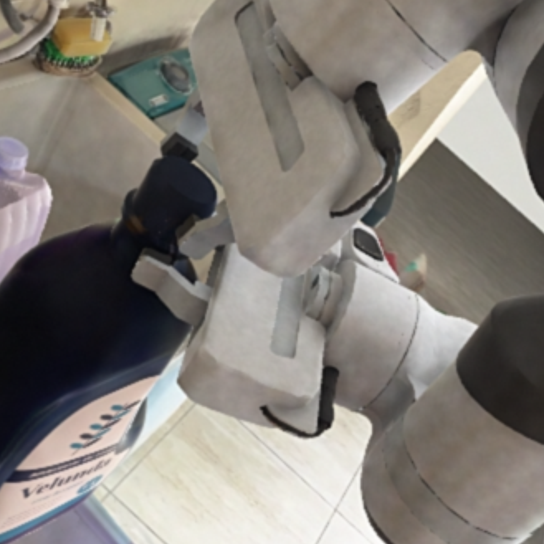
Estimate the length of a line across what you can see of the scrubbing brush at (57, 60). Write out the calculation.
Actual size ~ 9.5 cm
Endpoints: (36, 55), (95, 69)
Apparent size = sqrt((95 - 36)**2 + (69 - 55)**2) = 61 px
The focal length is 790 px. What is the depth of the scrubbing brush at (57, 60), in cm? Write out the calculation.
Depth = focal length * actual size / apparent size = 790 * 9.5 / 61 = 123.0 cm
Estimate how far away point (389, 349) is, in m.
0.48
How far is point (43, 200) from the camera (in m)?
1.03
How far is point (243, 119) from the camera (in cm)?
42.6
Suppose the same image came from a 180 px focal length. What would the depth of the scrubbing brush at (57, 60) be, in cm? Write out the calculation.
Depth = focal length * actual size / apparent size = 180 * 9.5 / 61 = 28.0 cm
